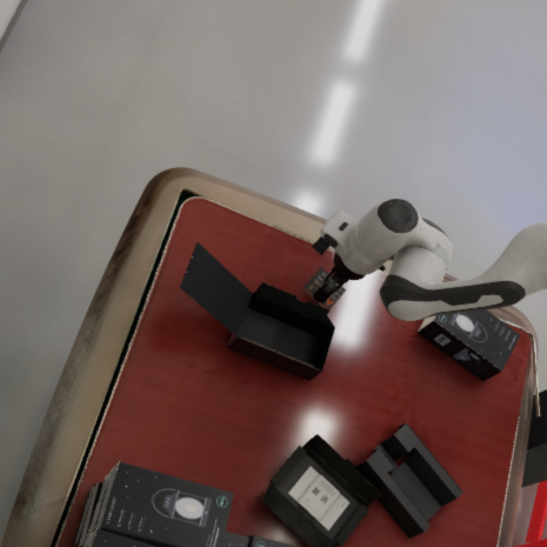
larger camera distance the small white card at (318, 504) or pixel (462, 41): Pixel (462, 41).
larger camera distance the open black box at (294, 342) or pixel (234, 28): Pixel (234, 28).
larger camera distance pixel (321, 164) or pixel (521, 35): Pixel (521, 35).
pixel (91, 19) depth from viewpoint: 289 cm.
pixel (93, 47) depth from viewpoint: 286 cm.
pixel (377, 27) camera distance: 324 cm.
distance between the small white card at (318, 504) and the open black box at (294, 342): 32 cm.
